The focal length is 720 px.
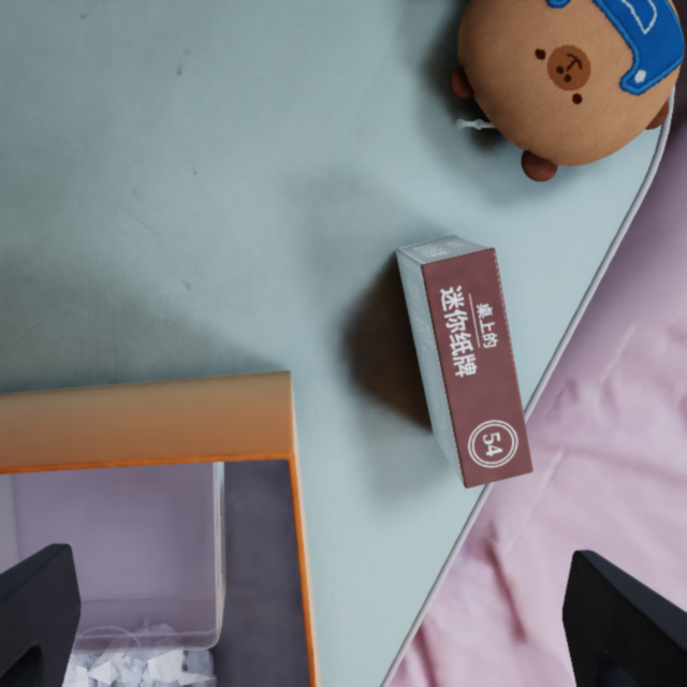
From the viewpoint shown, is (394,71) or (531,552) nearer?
(394,71)

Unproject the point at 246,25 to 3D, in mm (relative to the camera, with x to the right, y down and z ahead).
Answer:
(-27, -88, 198)

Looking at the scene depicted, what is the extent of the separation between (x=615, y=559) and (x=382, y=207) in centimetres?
22.4

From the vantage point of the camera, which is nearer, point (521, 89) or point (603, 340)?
point (521, 89)

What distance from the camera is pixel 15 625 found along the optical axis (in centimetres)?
9.1

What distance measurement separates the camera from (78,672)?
0.694ft

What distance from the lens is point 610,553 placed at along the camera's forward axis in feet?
1.109

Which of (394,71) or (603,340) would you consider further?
(603,340)

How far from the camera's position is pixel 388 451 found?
9.07 inches

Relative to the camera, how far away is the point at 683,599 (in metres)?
0.349

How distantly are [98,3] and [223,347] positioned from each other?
0.330 feet

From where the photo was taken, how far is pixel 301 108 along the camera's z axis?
204 millimetres

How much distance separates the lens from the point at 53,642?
0.104 meters

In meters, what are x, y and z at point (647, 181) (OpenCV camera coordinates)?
(0.092, -0.049, 0.216)

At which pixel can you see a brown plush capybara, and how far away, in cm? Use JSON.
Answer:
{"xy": [549, 90], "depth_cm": 17.9}

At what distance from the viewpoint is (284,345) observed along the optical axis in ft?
0.720

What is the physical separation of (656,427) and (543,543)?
2.92 inches

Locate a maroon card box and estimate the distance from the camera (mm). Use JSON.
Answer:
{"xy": [453, 325], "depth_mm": 179}

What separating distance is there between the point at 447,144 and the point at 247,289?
0.239 feet
